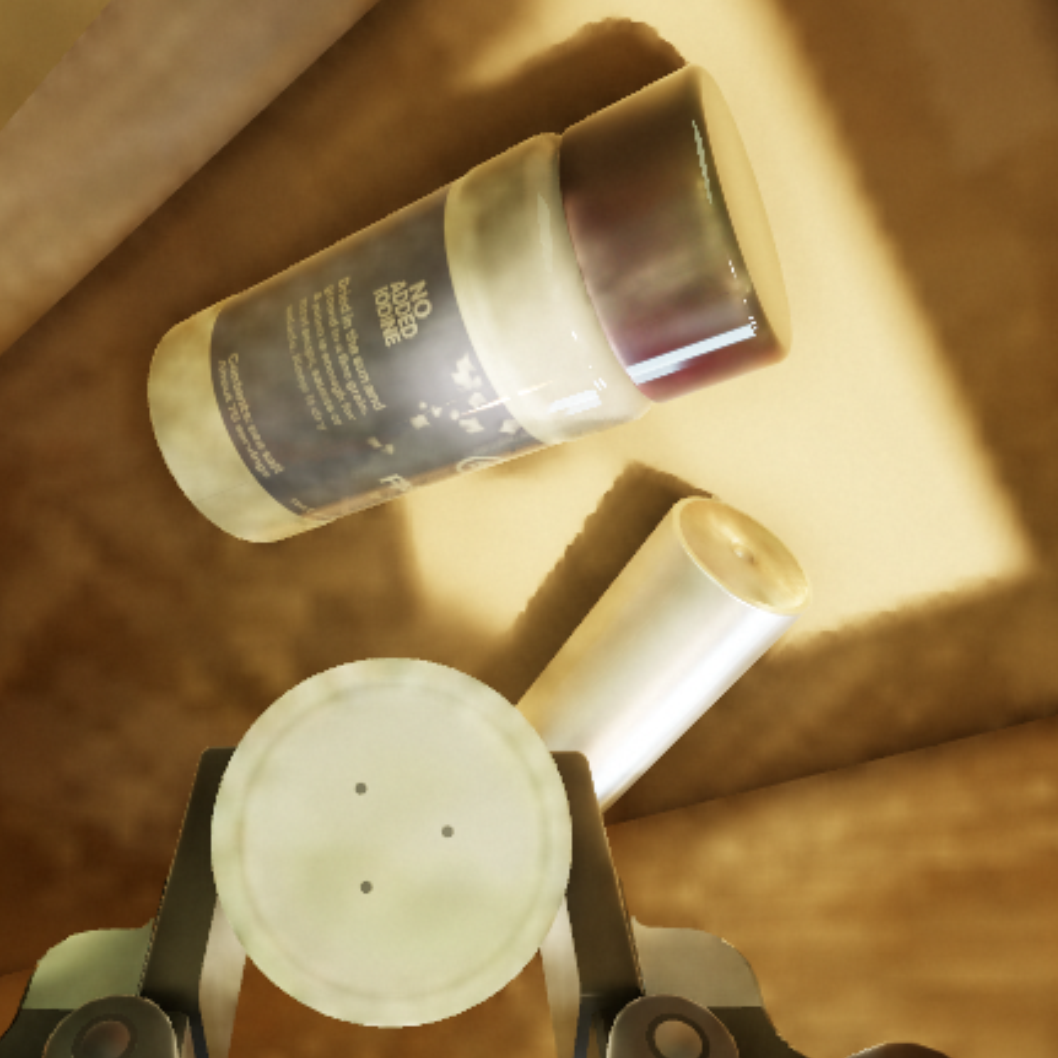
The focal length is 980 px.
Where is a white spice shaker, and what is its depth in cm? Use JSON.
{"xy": [460, 838], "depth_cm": 10.5}
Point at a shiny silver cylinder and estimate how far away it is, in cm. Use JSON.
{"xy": [639, 641], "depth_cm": 18.3}
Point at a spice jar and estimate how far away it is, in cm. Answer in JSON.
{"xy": [359, 337], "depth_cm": 15.2}
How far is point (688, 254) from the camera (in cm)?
12.8
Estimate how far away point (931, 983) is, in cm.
16.5
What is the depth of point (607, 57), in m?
0.156
